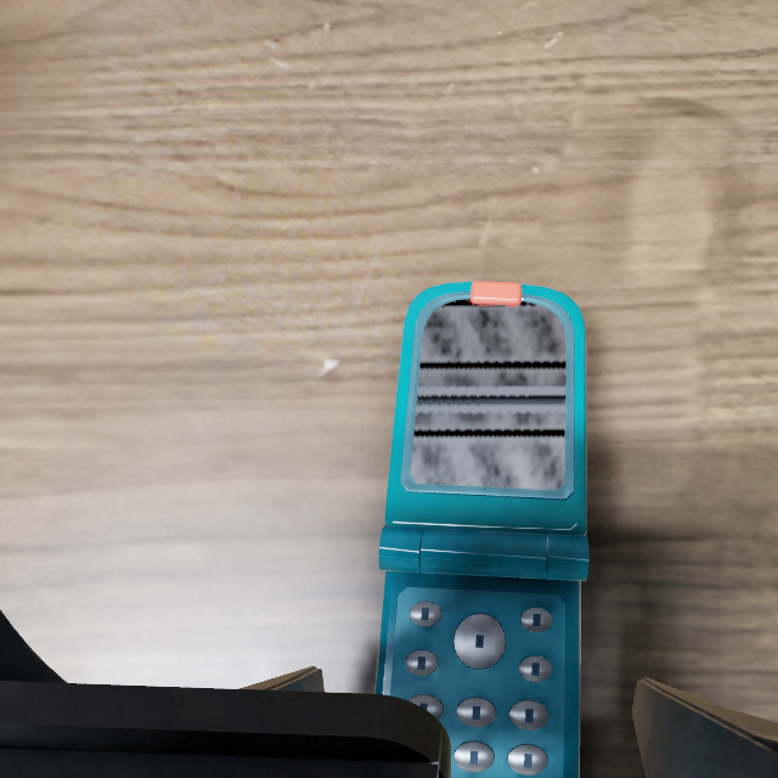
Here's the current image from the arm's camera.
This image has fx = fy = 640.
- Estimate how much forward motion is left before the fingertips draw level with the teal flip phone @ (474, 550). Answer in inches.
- 0.6 inches
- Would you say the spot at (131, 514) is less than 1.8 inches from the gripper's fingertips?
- no
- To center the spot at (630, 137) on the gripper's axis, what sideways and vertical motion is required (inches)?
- right: 1.9 inches; up: 4.5 inches
